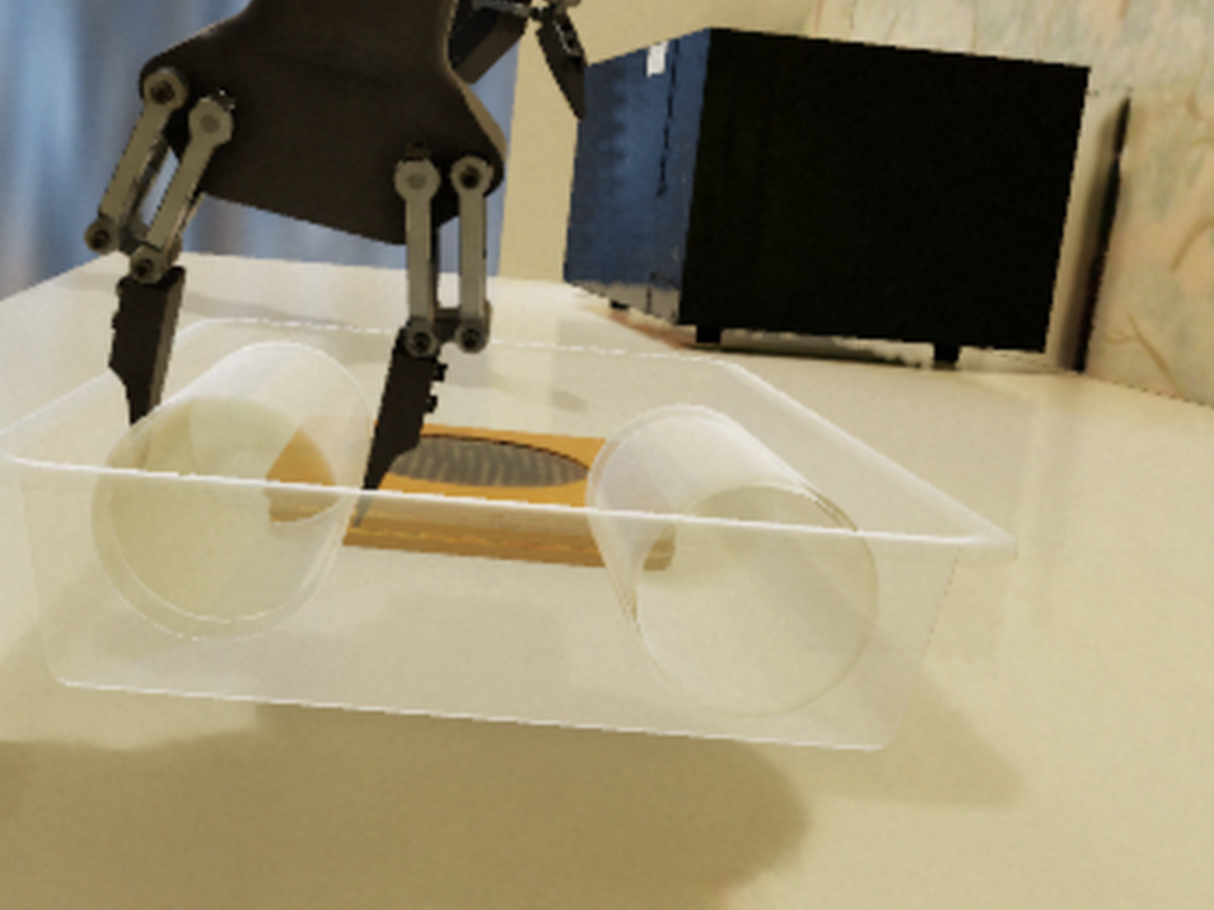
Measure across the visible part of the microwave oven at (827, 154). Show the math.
Actual size ~ 26.4 cm
Edges: (809, 335), (839, 39)
Size in pixels = sqrt((839 - 809)**2 + (335 - 39)**2) = 298 px
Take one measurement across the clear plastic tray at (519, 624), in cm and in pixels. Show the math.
Actual size ~ 21.7 cm
Edges: (21, 492), (954, 567)
Size in pixels = sqrt((954 - 21)**2 + (567 - 492)**2) = 936 px
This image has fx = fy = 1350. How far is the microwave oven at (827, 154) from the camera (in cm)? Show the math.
Depth = focal length * actual size / size in pixels = 1350 * 26.4 / 298 = 119.6 cm
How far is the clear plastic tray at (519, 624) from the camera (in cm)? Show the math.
Depth = focal length * actual size / size in pixels = 1350 * 21.7 / 936 = 31.3 cm
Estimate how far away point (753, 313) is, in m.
1.226
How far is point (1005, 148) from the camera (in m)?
1.224
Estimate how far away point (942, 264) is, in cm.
123.7
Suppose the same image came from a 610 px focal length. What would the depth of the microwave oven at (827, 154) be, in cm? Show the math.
Depth = focal length * actual size / size in pixels = 610 * 26.4 / 298 = 54.0 cm
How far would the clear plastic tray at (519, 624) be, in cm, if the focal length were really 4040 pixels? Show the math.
Depth = focal length * actual size / size in pixels = 4040 * 21.7 / 936 = 93.7 cm
